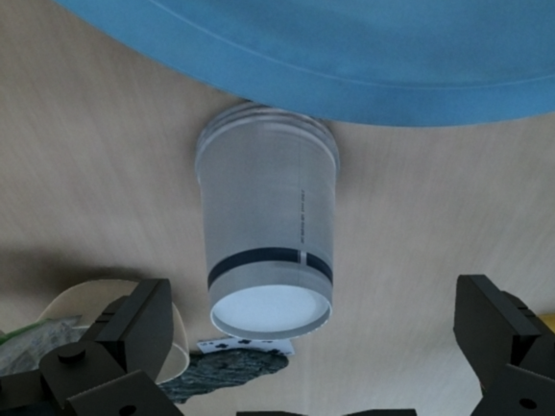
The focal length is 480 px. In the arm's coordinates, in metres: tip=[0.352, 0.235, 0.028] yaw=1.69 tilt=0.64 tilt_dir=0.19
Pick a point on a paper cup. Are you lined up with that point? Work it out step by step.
Paper cup: at (272, 261)
Where the gripper would land if lowered straight down: (293, 65)
Error right in the picture ≈ -0.014 m
Error up in the picture ≈ -0.033 m
Picture right, in the arm's axes = (cos(yaw), sin(yaw)) = (cos(1.69), sin(1.69)) = (-0.119, 0.993)
Picture up, in the arm's axes = (-sin(yaw), cos(yaw)) = (-0.993, -0.119)
Move = error right × picture right + error up × picture up = -0.014 × (-0.119, 0.993) + (-0.033) × (-0.993, -0.119) = (0.034, -0.010) m
Goal = tip + move = (0.352, 0.235) + (0.034, -0.010) = (0.386, 0.225) m
Distance to move = √(0.034² + (-0.010)²) = 0.035 m
Lined up (within 0.02 m)? 0.035 ≥ 0.02, so no
